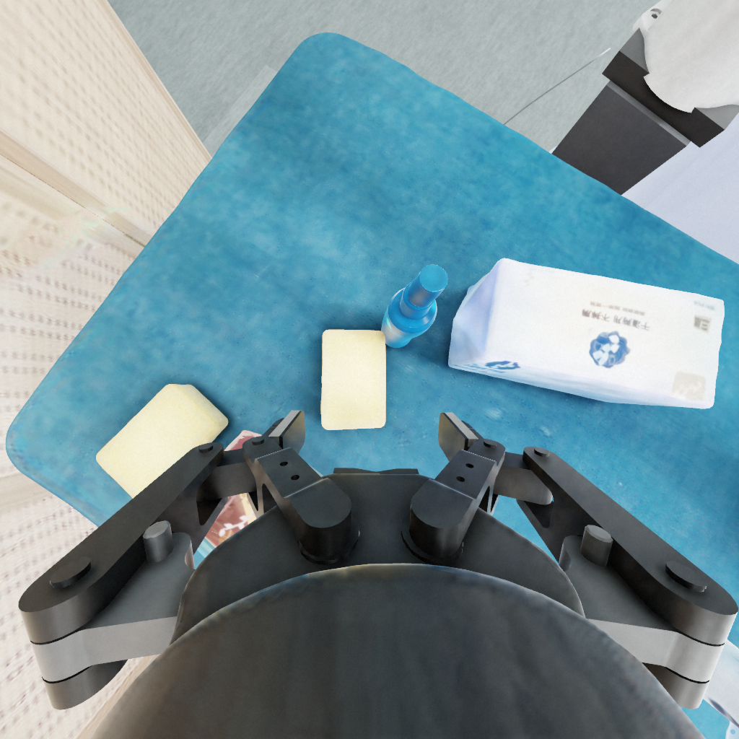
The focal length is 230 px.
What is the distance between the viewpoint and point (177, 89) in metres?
1.126

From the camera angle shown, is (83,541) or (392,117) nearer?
(83,541)

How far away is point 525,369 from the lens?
20.2 centimetres

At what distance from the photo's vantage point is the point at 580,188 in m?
0.305

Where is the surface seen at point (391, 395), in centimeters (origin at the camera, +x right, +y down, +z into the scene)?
(2.7, 3.2, 28.0)

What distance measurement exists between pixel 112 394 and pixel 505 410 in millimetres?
477

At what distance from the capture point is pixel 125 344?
27.8 centimetres

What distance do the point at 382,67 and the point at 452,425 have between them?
1.592 feet

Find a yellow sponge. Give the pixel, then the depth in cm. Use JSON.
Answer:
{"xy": [352, 401], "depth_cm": 24.7}

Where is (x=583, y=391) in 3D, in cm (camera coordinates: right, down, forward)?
(23.3, 2.4, 24.8)

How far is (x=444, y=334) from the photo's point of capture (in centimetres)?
28.7

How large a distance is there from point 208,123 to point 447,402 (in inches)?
68.49

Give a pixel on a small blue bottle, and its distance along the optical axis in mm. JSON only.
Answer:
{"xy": [407, 321], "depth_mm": 183}

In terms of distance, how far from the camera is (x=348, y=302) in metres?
0.288

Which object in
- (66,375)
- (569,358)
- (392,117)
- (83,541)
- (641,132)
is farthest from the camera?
(641,132)

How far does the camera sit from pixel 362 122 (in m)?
0.307

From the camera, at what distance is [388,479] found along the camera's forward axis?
0.077m

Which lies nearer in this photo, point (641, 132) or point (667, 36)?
point (667, 36)

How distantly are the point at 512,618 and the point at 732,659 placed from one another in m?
0.501
